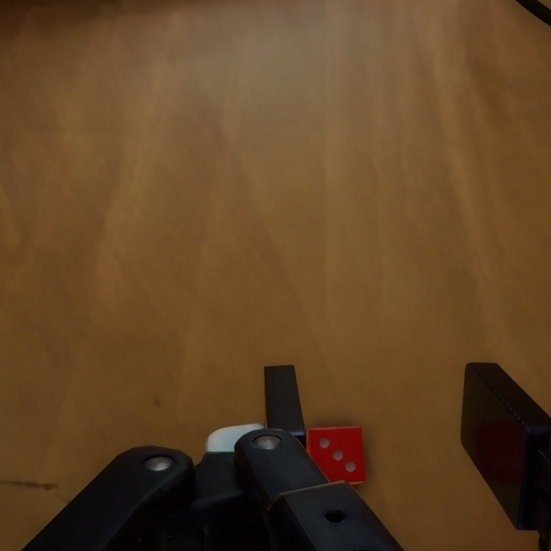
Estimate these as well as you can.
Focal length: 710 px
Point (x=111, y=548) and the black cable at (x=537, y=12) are 22cm apart.
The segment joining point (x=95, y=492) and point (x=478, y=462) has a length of 9cm.
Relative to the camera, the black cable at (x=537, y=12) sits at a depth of 24cm.
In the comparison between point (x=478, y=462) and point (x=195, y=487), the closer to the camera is point (x=195, y=487).
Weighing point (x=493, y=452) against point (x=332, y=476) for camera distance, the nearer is point (x=493, y=452).
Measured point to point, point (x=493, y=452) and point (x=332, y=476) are 6cm apart.
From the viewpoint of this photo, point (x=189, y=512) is 11cm away.
